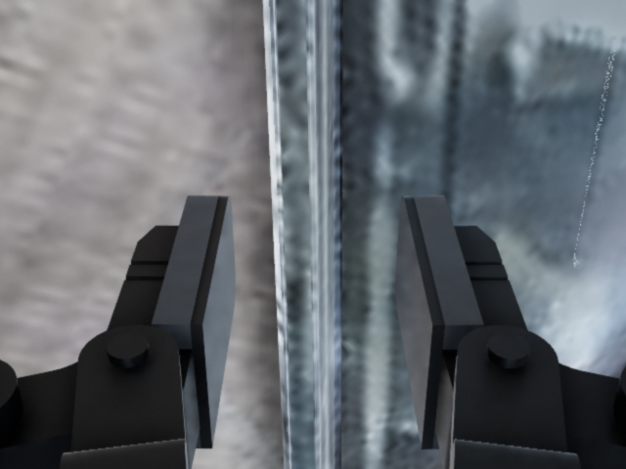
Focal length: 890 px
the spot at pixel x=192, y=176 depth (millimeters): 175
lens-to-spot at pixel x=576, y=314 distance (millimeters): 241
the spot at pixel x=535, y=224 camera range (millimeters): 218
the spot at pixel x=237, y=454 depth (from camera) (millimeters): 218
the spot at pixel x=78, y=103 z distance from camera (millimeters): 159
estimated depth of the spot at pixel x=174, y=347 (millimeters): 109
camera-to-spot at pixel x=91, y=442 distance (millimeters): 96
